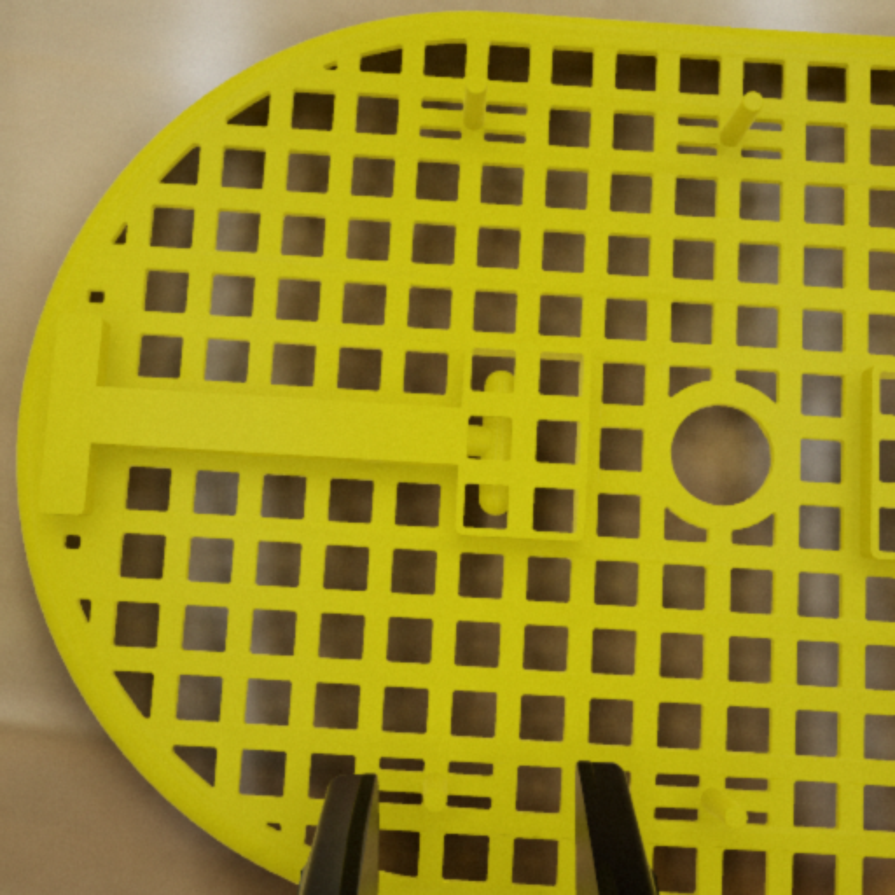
The sideways correction needed to align the end effector with the spot at [142, 289] is 2 inches left.
The TCP reaches the yellow strainer insert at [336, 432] after a tool-frame translation of 1 inch left, 2 inches up and 1 inch forward.
Laterally, the spot at [67, 163] lies away from the gripper tips by 3 inches left.
The remaining forward travel before the fingers are even with the spot at [67, 163] is 3 inches.
The fingertips would draw even with the spot at [226, 312] after a forward move of 2 inches.
In the gripper's forward direction, the gap from the tips to the spot at [142, 289] measures 2 inches.
To face the spot at [226, 312] head-on, the hand should translate 2 inches left and 3 inches up.
In the gripper's frame, the spot at [67, 163] sits relative to its pointing line, up or down, at 4 inches up.
